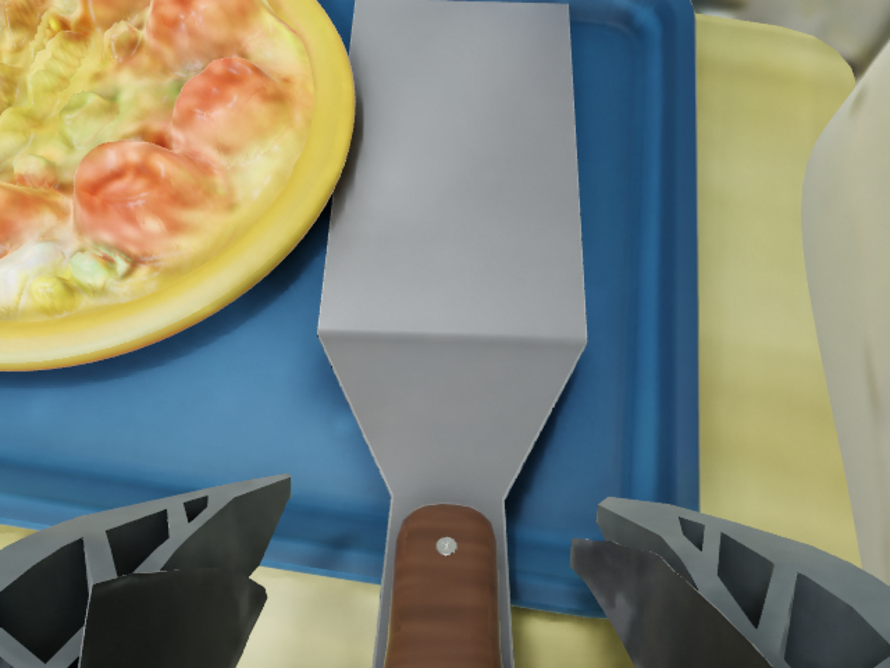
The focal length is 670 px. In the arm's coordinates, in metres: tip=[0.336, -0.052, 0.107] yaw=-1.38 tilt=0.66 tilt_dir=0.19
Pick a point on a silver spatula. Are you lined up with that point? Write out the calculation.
Silver spatula: at (479, 281)
Spot straight below the gripper: (437, 538)
Offset right in the image ≈ 0.009 m
Offset up in the image ≈ 0.078 m
Image right, in the arm's axes = (cos(yaw), sin(yaw)) = (cos(-1.38), sin(-1.38)) = (0.190, -0.982)
Image up, in the arm's axes = (-sin(yaw), cos(yaw)) = (0.982, 0.190)
Move = offset right × image right + offset up × image up = 0.009 × (0.190, -0.982) + 0.078 × (0.982, 0.190) = (0.078, 0.006) m
Goal = tip + move = (0.336, -0.052) + (0.078, 0.006) = (0.414, -0.046) m
Distance to move = √(0.078² + 0.006²) = 0.078 m
Lined up (within 0.02 m)? 0.078 ≥ 0.02, so no
